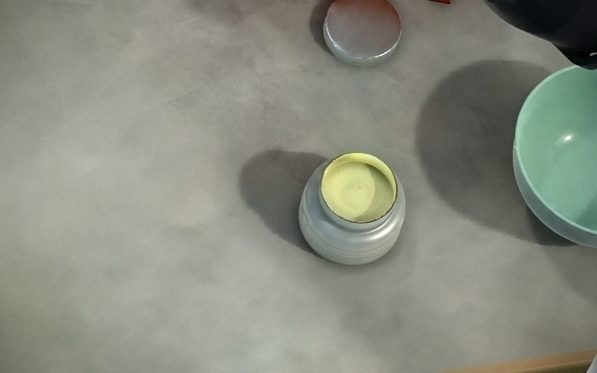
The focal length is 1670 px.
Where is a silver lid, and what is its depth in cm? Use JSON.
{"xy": [371, 23], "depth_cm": 137.3}
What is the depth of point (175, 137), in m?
1.329
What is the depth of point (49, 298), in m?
1.262
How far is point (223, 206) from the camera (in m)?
1.307
